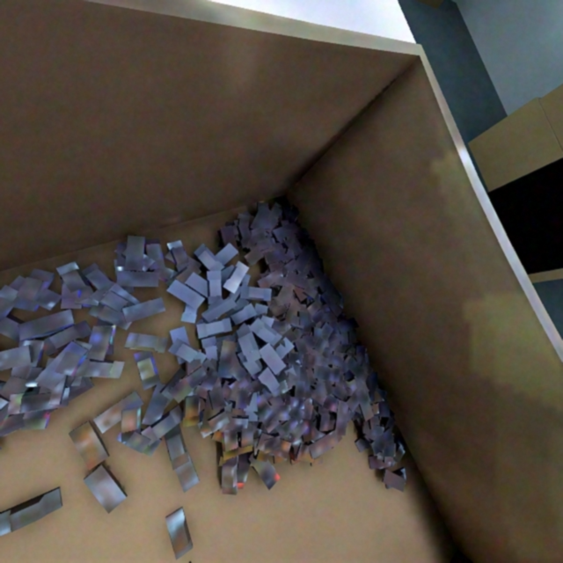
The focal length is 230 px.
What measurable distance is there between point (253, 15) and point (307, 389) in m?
0.105

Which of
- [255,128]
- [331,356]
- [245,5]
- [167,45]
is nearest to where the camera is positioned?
[167,45]

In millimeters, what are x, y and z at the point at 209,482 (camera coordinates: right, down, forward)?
(-26, 73, 85)

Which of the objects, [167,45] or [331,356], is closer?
[167,45]

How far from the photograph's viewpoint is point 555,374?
0.056 m

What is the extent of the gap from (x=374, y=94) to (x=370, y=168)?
0.062 feet

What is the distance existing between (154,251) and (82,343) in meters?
0.038

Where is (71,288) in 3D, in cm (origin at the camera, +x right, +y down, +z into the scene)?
(-6.7, 0.2, 7.4)

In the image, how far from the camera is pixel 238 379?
86mm

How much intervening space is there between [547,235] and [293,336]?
463mm

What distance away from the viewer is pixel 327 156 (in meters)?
0.090

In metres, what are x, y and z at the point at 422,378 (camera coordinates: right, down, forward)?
(0.057, 0.039, 0.094)

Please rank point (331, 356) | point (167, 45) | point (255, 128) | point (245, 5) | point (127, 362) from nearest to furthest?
point (167, 45) < point (255, 128) < point (127, 362) < point (331, 356) < point (245, 5)

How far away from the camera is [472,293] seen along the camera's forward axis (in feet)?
0.206

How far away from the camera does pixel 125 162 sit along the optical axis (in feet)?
0.166

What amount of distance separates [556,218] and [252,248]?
46.5cm

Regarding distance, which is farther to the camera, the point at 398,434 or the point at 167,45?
the point at 398,434

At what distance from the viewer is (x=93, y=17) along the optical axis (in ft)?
0.086

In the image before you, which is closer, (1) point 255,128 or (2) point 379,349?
(1) point 255,128

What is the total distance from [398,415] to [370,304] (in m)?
0.064

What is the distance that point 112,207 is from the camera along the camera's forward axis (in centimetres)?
6.6

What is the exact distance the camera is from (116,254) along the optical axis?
88mm

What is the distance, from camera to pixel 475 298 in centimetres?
6.3
